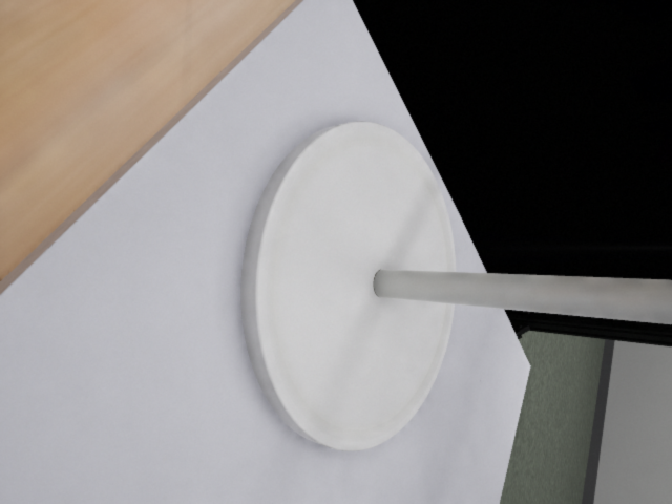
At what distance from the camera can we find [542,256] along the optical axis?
5.581ft

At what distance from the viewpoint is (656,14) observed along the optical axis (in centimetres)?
90.4

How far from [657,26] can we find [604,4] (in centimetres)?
12.5

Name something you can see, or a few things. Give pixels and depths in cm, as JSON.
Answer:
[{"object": "white stand", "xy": [354, 215], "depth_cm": 26.1}]

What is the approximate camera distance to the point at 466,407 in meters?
0.41

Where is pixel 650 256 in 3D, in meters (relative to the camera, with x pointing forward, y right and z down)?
(1.456, 1.080, 0.016)

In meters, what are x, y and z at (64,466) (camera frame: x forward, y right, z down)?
(0.154, -0.099, 0.078)

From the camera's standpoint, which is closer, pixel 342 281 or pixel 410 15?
pixel 342 281

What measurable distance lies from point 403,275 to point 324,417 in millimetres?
95

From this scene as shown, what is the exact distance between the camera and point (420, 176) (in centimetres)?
32.0

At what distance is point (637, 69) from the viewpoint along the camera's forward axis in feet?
3.39

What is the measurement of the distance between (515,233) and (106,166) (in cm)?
166.4

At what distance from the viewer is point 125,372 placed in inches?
6.70

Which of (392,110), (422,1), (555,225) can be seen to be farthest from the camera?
(555,225)

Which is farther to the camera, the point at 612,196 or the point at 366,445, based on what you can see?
the point at 612,196

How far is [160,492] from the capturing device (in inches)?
7.12

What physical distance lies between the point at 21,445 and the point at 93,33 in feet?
0.53

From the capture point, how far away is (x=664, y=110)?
107.6 cm
